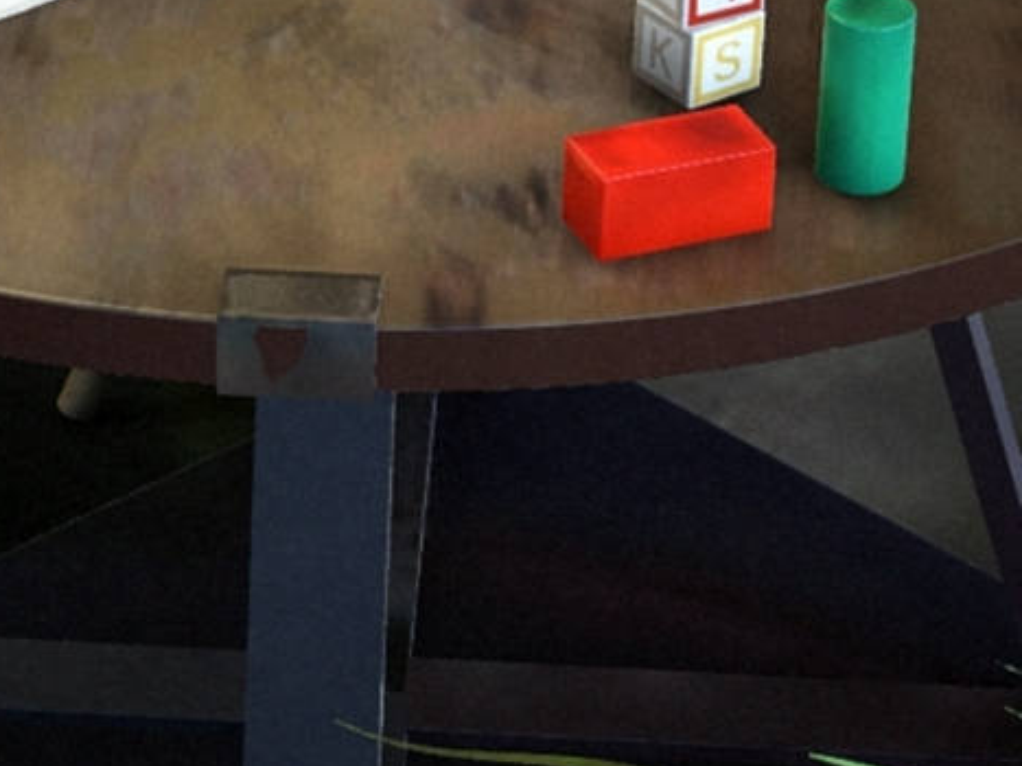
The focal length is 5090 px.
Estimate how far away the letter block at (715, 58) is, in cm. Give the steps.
True span ≈ 4.2 cm
Opposite edges: (634, 48), (761, 64)
Apparent span = √((761 − 634)² + (64 − 48)²) = 128 px
Distance from the camera = focal length × true span / apparent span = 5090 × 4.2 / 128 = 167.0 cm
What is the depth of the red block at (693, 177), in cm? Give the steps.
True span ≈ 6.7 cm
Opposite edges: (562, 202), (774, 163)
Apparent span = √((774 − 562)² + (202 − 163)²) = 216 px
Distance from the camera = focal length × true span / apparent span = 5090 × 6.7 / 216 = 157.9 cm
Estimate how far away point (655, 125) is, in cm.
158.6
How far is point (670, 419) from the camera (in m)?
2.281
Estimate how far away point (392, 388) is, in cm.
155.0
